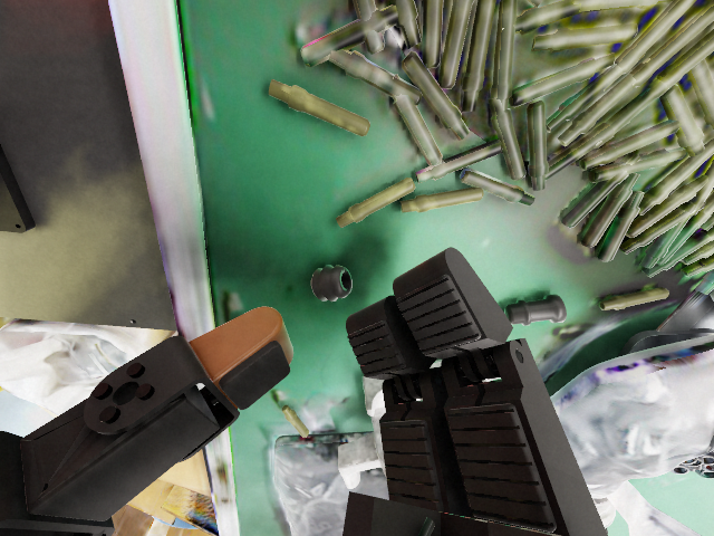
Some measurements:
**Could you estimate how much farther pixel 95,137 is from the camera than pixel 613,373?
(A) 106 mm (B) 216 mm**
B

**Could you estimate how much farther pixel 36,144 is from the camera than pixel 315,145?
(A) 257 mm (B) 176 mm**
A

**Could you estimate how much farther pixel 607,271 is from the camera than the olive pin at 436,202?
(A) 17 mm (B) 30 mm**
B

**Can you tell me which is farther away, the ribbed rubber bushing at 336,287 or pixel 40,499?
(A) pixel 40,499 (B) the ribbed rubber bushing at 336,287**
B

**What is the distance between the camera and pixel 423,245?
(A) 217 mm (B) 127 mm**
B

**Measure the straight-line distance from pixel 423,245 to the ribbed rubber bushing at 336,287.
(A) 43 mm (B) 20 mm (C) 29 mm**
A

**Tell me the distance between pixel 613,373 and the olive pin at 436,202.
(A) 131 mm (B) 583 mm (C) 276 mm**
A

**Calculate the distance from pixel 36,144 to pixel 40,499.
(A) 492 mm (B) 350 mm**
A

